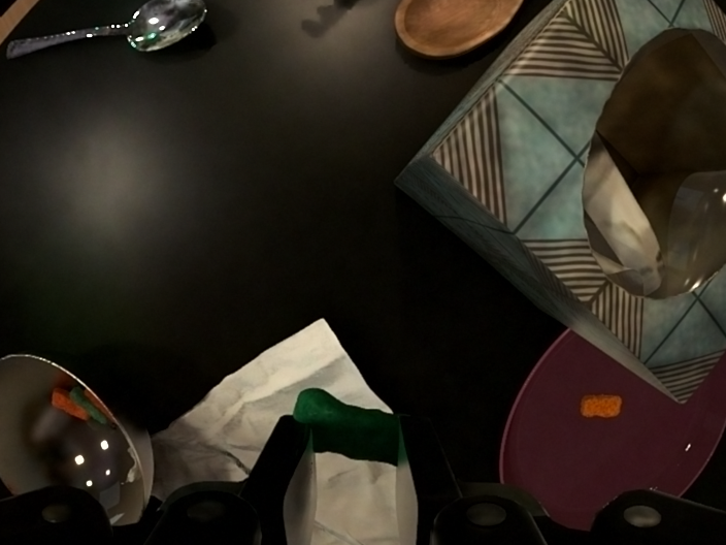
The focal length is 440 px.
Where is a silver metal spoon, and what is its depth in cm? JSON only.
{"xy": [147, 25], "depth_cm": 21.1}
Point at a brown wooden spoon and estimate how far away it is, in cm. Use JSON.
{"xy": [440, 29], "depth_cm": 20.9}
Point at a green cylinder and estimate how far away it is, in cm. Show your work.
Position in the image: (341, 427)
Opposite edges: (293, 414), (399, 440)
Apparent span = sqrt((399 - 293)**2 + (440 - 414)**2) = 109 px
Physical span ~ 2.2 cm
Depth = focal length * physical span / apparent span = 440 * 2.2 / 109 = 8.9 cm
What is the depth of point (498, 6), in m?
0.20
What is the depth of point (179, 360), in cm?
24.5
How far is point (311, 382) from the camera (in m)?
0.23
